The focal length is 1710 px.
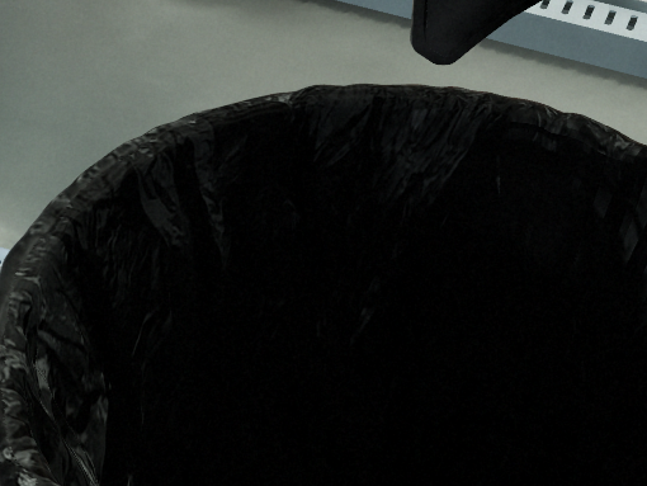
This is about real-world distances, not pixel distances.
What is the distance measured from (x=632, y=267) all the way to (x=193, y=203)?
0.468 ft

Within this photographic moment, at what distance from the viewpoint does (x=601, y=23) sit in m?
1.113

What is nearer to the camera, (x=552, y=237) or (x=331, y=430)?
(x=552, y=237)

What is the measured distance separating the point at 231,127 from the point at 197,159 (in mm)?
15

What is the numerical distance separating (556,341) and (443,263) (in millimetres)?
46

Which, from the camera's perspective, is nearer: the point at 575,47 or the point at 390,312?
the point at 390,312

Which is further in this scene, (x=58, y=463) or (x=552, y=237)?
(x=552, y=237)

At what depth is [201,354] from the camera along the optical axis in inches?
22.33

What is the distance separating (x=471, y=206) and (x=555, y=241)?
0.030m

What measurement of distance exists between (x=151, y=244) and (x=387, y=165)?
8.8 cm

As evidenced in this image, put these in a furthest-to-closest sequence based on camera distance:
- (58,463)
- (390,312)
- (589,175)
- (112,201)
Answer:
(390,312) > (589,175) > (112,201) > (58,463)

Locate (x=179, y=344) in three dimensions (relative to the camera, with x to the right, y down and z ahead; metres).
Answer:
(-0.047, 0.033, 0.560)

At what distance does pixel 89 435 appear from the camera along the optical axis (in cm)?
51.7

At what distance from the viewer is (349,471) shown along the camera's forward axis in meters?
0.622

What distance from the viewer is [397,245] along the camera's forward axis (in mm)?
582

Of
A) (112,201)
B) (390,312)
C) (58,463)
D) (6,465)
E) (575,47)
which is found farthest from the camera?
(575,47)

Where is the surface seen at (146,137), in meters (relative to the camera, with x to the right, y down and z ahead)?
(-0.056, -0.033, 0.537)

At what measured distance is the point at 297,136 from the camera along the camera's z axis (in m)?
0.560

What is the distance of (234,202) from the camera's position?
0.559 meters

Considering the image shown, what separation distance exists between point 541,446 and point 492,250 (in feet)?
0.241

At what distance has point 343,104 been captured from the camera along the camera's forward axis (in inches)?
22.04

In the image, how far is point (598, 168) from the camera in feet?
1.812

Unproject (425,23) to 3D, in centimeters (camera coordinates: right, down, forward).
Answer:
(3.0, -6.5, 50.7)
